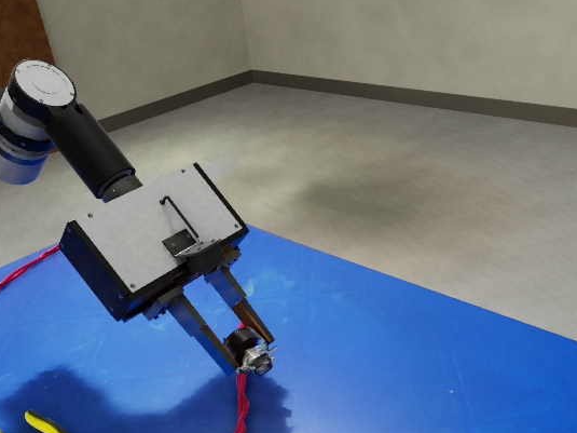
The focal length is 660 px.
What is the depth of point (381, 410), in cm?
59.0
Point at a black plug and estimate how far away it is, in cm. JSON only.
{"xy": [252, 344], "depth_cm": 57.5}
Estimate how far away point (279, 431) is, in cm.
58.2
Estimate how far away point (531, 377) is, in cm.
60.5
